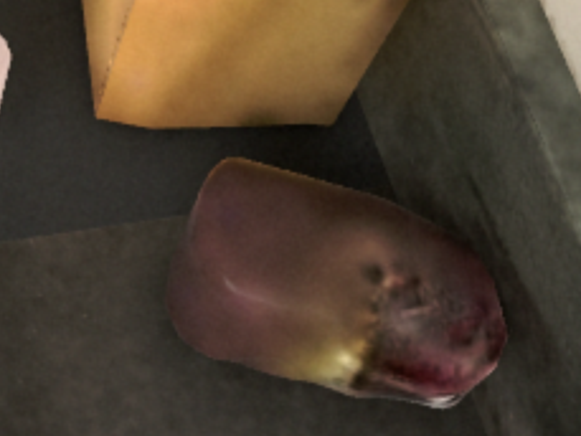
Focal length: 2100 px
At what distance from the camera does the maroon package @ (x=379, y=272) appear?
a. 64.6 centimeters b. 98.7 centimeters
a

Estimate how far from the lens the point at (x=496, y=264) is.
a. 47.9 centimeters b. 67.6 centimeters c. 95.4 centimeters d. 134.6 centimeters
b

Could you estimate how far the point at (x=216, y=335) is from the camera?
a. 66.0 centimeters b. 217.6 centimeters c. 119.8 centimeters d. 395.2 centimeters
a

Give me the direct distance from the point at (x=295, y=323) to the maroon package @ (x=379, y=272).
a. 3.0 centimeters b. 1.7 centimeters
a

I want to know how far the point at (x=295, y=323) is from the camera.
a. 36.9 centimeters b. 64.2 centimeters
b

